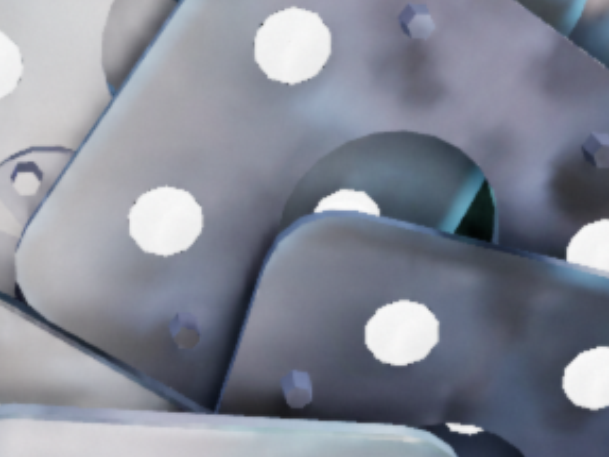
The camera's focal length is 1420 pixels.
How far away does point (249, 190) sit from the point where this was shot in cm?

The camera is 12.3 centimeters from point (249, 190).

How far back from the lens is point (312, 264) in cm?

That's 12.1 centimeters.

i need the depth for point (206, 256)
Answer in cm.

Approximately 12.5 centimeters.

